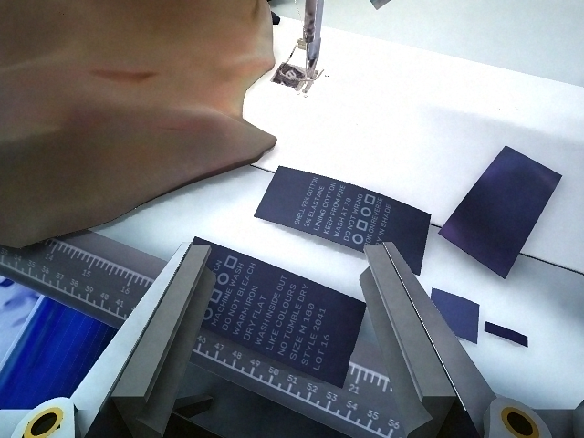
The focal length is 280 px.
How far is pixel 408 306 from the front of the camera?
8.8cm

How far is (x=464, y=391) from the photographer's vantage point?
0.065 metres

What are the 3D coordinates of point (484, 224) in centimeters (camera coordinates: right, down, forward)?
(11.2, 0.3, 16.6)

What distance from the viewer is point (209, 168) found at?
6.85 inches

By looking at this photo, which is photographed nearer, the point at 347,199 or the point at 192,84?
the point at 347,199

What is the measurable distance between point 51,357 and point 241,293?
61.8 centimetres

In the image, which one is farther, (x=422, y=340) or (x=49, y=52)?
(x=49, y=52)

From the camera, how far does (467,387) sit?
66 mm

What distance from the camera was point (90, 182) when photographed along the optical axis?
17.1 cm

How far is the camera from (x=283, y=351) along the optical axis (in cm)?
13.2

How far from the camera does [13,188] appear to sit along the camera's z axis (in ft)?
0.559

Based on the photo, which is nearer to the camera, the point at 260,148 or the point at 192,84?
the point at 260,148

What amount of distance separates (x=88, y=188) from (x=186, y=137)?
0.065 meters

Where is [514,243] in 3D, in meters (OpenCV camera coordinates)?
(0.125, 0.014, 0.160)

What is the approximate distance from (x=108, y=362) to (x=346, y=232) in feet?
0.391

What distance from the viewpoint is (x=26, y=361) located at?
1.596 ft

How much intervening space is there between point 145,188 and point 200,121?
2.12 inches
